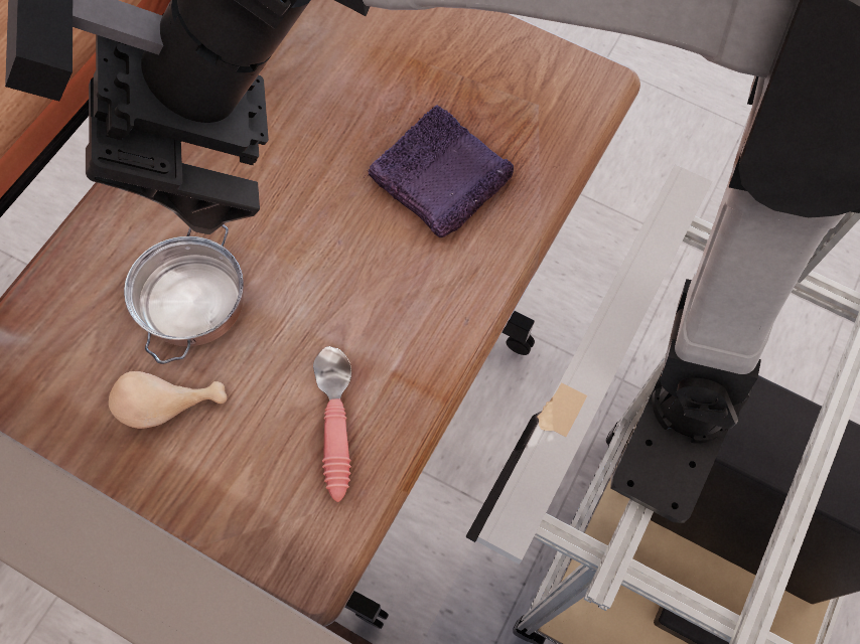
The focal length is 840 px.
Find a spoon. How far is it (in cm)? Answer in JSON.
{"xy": [329, 377], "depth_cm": 73.3}
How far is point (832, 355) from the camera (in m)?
1.484
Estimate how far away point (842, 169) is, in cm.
36.4
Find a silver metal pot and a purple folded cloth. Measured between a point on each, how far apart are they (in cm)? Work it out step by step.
Silver metal pot: at (186, 308), depth ~ 74.8 cm
Purple folded cloth: at (443, 177), depth ~ 79.8 cm
Difference across the image ~ 26.1 cm
Depth difference = 79.8 - 74.8 = 5.0 cm
Straight-line distance = sqrt(difference across the image**2 + depth difference**2) = sqrt(26.1**2 + 5.0**2) = 26.6 cm
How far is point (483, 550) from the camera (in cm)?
132.0
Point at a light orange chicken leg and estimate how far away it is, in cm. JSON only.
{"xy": [142, 400], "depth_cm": 68.0}
